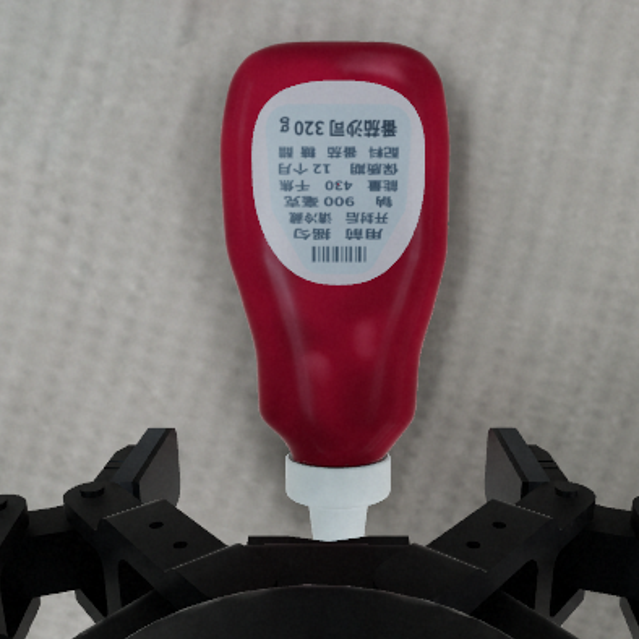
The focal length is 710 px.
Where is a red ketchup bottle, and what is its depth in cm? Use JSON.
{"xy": [365, 248], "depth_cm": 23.3}
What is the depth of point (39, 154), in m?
0.273
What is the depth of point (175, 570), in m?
0.109
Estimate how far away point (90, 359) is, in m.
0.283
